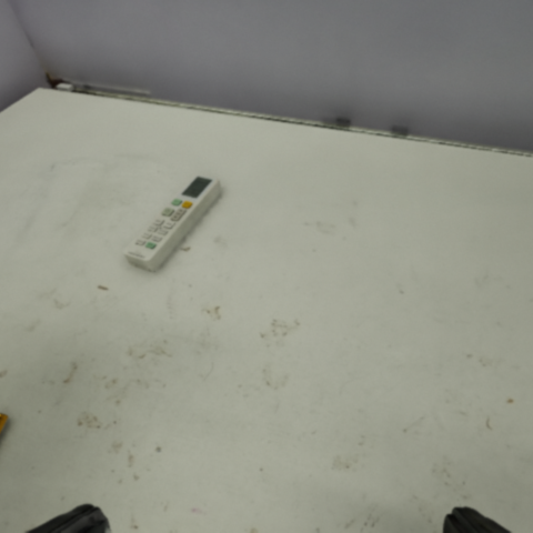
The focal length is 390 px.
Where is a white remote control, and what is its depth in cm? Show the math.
Location: (202, 188)
Edge pixels: (161, 210), (186, 232)
Span in the image = √((186 − 161)² + (232 − 210)²) = 33 px
Real span ≈ 3.8 cm
Distance = focal length × real span / span in the image = 390 × 3.8 / 33 = 44.9 cm
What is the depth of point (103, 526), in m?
0.105
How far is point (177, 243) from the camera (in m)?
0.445
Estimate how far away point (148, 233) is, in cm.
43.0
